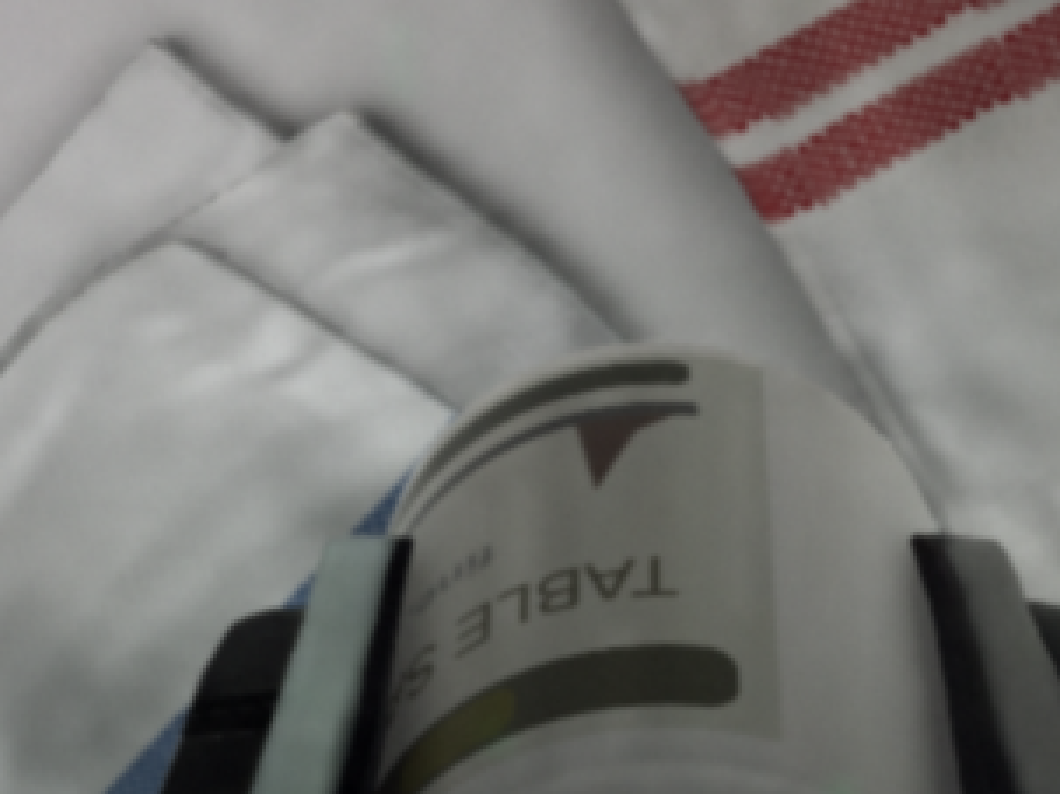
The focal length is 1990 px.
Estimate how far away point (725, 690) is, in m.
0.112
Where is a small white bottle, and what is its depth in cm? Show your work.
Pixel: (624, 547)
Edge pixels: (398, 634), (936, 634)
Size in pixels = 936 − 398 = 538 px
Actual size ≈ 3.6 cm
Depth = focal length × actual size / size in pixels = 1990 × 3.6 / 538 = 13.3 cm
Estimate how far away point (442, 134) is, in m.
0.304
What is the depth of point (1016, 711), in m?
0.120
